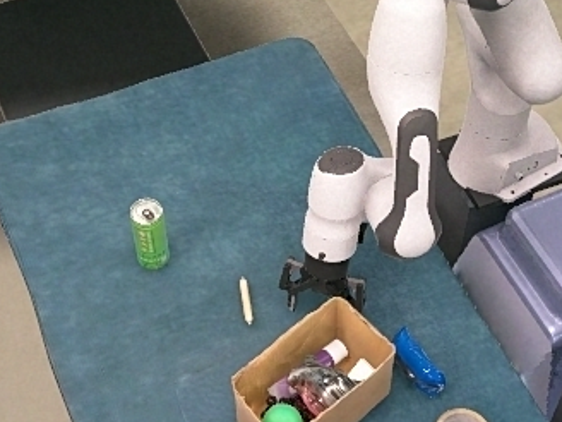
### Give me the direct distance from the green can at 148,249 to the yellow tape roll at 458,415. No need to be exact.
Roughly 2 feet

### Distance of the yellow tape roll at 458,415 from the lens? No need to be exact.
Roughly 6 feet

### Let me check the distance from point 364,170 to the cardboard box at 346,325. No need to be exact.
Roughly 1 foot

### whether the cardboard box at 346,325 is farther from the viewer than point 449,249
No

### How far is the blue packet at 406,347 from where the picture was taken? No need to be exact.
Roughly 6 feet

### Tell me how far into the scene the green can at 148,249 sits, measured from the camera. No need to be exact.
Roughly 6 feet

### Where along the depth axis is point 122,60, counting from the camera? No need to be exact.
Roughly 9 feet

### Point 23,83 — depth? No need to be exact.
Roughly 9 feet

